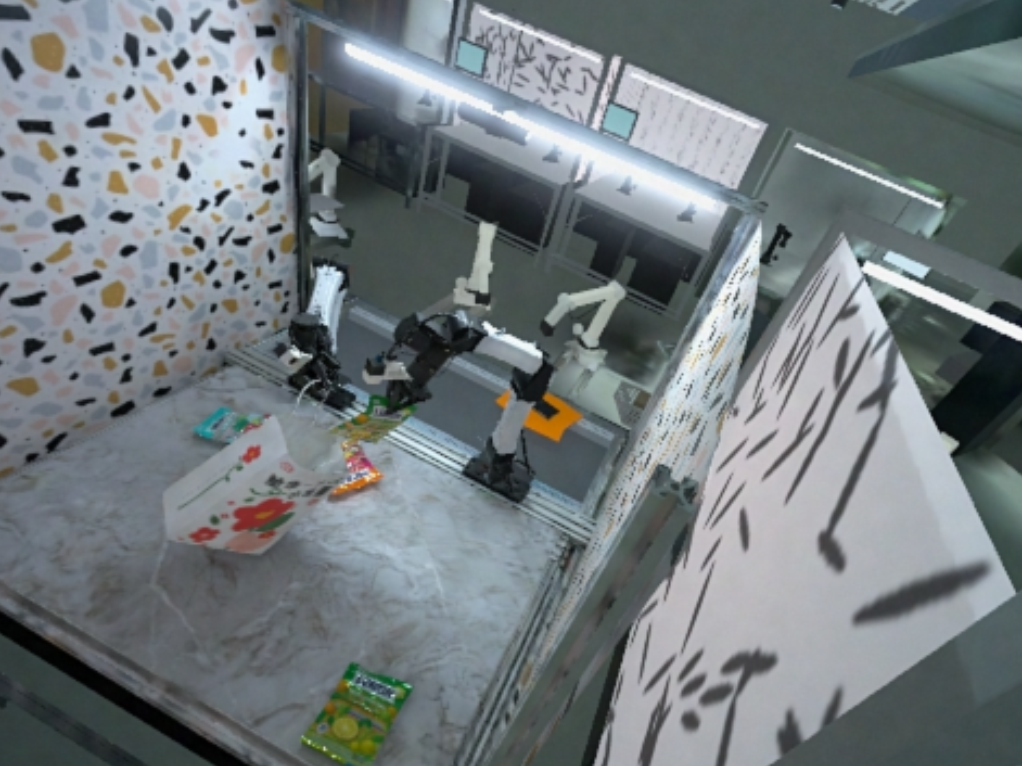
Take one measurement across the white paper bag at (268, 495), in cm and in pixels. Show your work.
Physical span ~ 22.8 cm
Edges: (230, 442), (292, 527)
Span in pixels = sqrt((292 - 230)**2 + (527 - 442)**2) = 105 px
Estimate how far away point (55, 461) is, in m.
1.145
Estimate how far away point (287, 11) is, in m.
1.300
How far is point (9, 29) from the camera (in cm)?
86.9
